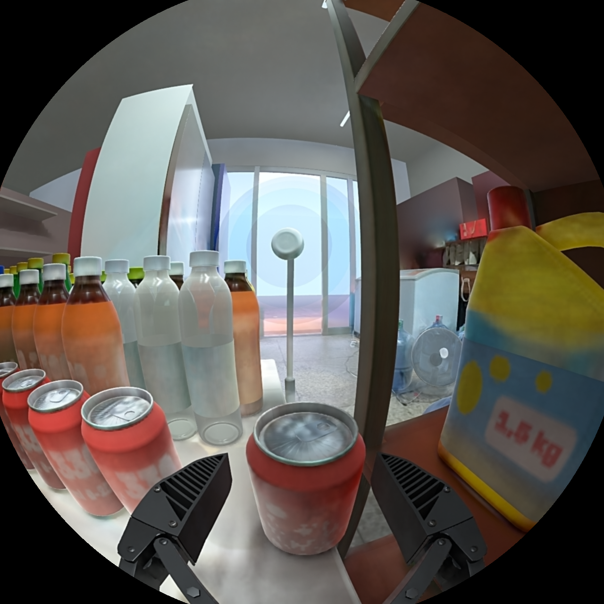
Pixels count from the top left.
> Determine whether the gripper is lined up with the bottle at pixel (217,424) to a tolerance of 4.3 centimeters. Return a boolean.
false
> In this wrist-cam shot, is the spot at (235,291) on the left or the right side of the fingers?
Left for the spot at (235,291).
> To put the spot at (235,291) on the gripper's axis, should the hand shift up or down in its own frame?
Go up.
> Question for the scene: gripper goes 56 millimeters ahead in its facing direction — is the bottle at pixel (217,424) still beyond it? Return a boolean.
true
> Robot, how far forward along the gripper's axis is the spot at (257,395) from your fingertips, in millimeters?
That'd be 176 millimeters.
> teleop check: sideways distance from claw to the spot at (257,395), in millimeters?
Maybe 62 millimeters left.
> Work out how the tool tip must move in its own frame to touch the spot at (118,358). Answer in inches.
Go 7 inches left, 2 inches up and 1 inch forward.
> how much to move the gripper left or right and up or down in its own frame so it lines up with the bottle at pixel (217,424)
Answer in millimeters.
Shift 92 millimeters left and 38 millimeters down.
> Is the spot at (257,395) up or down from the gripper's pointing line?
It's down in the gripper's frame.
